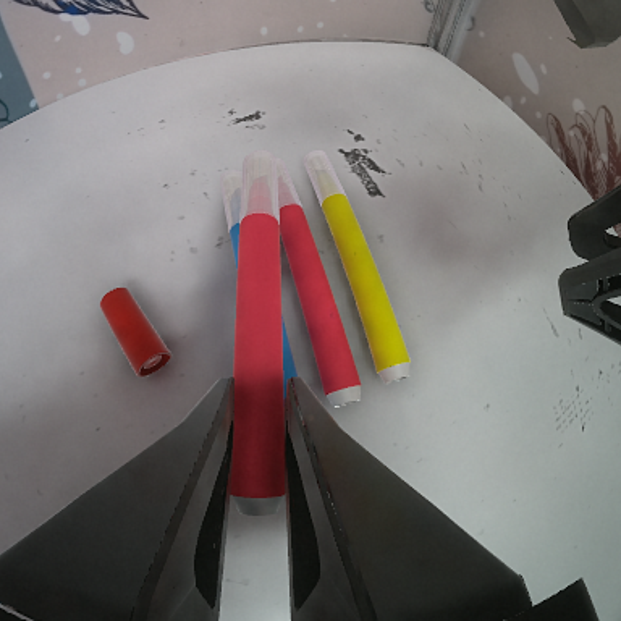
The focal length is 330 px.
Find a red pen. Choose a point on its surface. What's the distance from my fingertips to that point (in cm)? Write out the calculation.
Where the fingertips would meet: pixel (258, 397), depth ≈ 9.6 cm
Red pen: pixel (253, 388), depth ≈ 8.9 cm
Forward = object depth - fingertip depth = 8.9 - 9.6 = -0.7 cm
Right of the fingertips ≈ -0.1 cm
Down from the fingertips ≈ -0.4 cm
Distance = √(forward² + right² + down²) = √((-0.7)² + (-0.1)² + (-0.4)²) = 0.8 cm
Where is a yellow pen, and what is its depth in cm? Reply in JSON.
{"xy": [343, 225], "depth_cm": 15.5}
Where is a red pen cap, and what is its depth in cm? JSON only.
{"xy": [152, 351], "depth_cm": 12.4}
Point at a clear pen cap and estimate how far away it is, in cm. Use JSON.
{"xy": [256, 165], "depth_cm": 12.6}
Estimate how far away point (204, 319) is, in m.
0.149
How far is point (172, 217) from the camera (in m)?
0.172
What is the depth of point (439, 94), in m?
0.255
